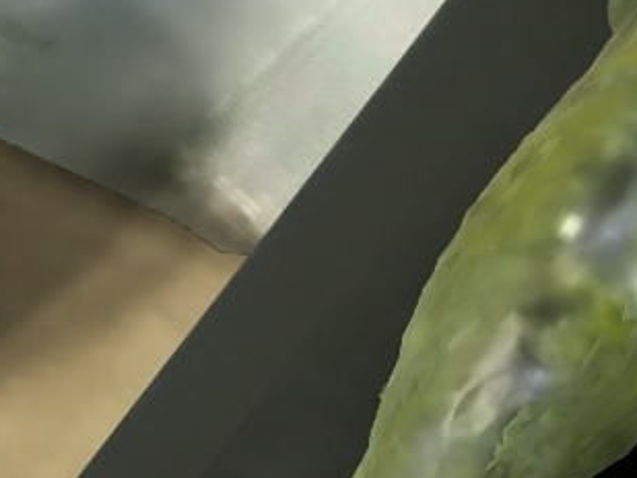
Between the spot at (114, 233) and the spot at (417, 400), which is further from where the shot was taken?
the spot at (114, 233)
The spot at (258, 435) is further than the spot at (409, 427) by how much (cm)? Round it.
5 cm
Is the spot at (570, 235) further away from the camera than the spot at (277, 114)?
nope
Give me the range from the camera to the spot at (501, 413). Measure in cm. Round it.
28 cm
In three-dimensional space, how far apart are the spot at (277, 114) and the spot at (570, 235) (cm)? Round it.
31 cm
